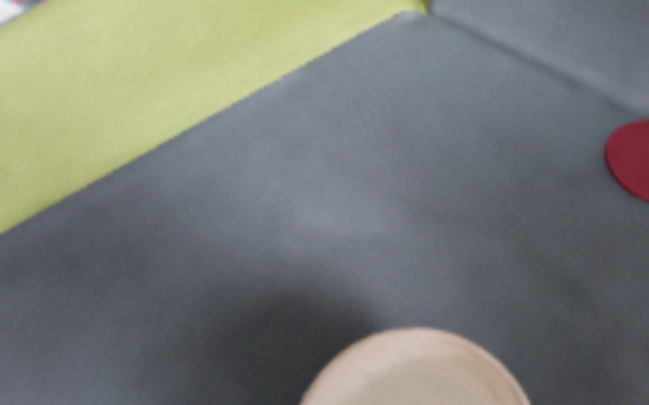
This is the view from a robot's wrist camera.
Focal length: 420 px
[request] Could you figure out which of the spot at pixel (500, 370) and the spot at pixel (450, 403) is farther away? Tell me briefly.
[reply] The spot at pixel (450, 403) is the farther one.
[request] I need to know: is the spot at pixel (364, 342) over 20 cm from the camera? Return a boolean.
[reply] False
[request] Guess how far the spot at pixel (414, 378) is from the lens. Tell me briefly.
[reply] Maybe 19.4 cm.
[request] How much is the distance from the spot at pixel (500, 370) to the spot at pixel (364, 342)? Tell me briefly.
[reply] They're about 4.6 cm apart.
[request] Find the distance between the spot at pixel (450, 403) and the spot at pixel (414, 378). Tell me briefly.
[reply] Looks like 2.2 cm.
